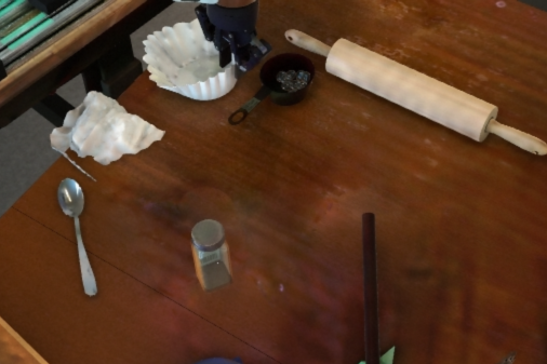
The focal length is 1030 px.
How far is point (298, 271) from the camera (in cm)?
140.6
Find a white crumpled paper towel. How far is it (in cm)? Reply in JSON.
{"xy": [108, 143], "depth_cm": 154.7}
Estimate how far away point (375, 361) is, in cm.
126.8
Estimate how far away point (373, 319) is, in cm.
129.8
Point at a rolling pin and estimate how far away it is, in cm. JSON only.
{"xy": [439, 106], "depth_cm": 150.8}
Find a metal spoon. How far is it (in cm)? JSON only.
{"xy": [75, 201], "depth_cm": 149.4}
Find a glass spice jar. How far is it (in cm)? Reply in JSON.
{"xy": [210, 275], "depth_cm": 135.8}
